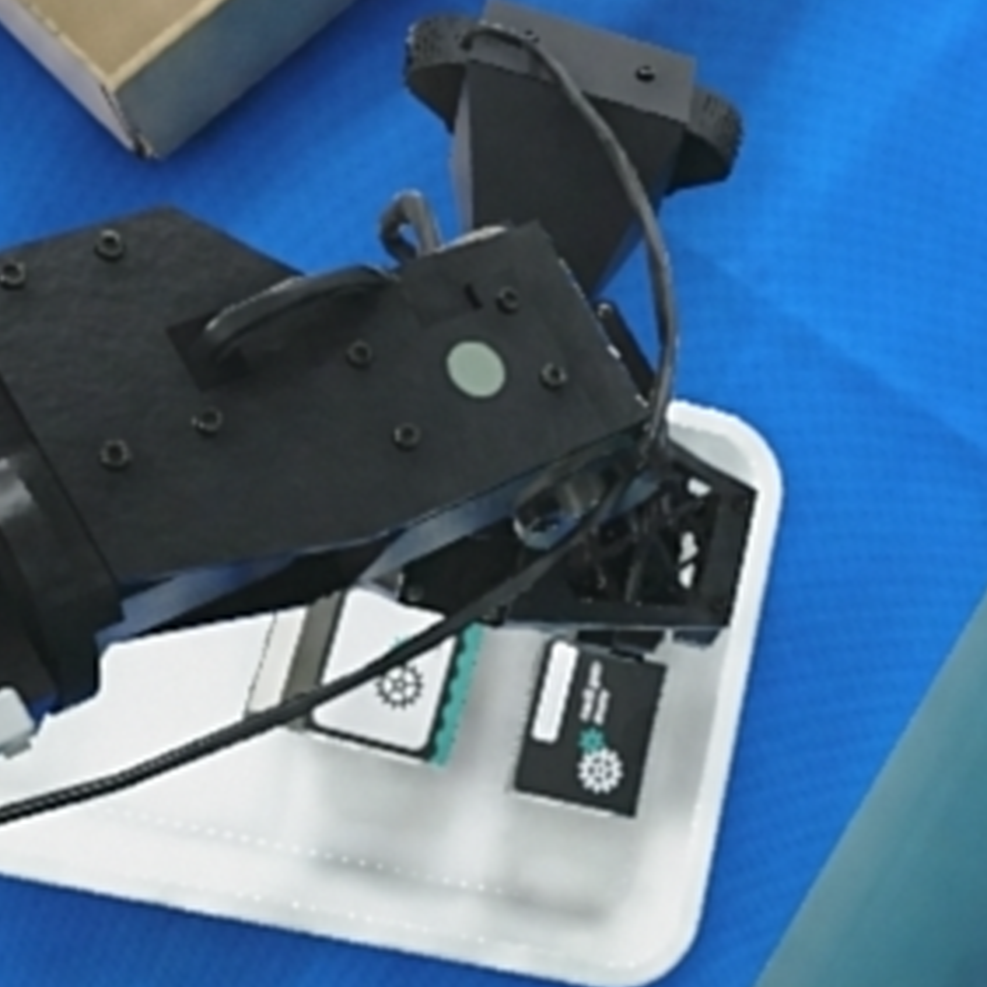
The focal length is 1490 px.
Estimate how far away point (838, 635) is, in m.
0.625
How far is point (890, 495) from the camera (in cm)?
63.7
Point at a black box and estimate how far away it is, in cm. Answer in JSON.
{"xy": [568, 754], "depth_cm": 53.9}
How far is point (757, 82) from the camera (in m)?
0.651
